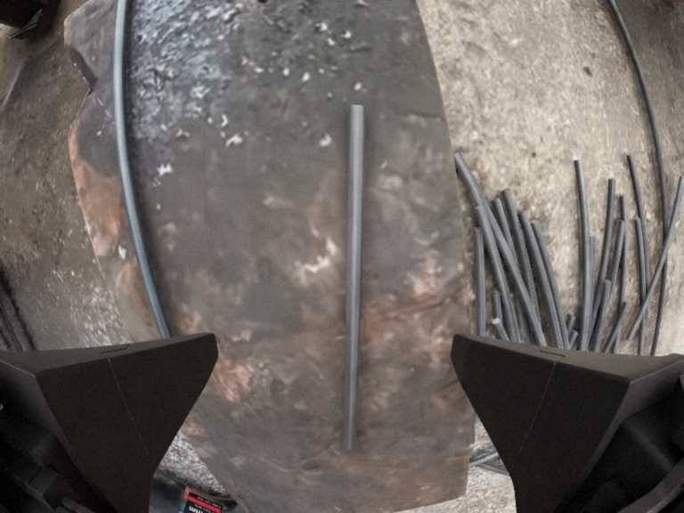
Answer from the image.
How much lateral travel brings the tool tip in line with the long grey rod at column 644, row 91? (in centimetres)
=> 24.3 cm right
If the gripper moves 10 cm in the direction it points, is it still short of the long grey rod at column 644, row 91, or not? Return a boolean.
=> False
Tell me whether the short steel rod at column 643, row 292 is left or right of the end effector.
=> Right
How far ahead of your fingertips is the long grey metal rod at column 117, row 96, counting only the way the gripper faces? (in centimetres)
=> 1.0 cm
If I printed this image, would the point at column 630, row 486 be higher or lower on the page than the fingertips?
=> Lower
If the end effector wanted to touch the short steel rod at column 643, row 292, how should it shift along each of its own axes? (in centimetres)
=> 26.1 cm right, 1.6 cm down, 6.9 cm forward
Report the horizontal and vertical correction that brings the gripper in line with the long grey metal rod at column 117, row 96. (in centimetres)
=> 8.9 cm left, 9.8 cm up
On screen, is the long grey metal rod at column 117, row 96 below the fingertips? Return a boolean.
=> False
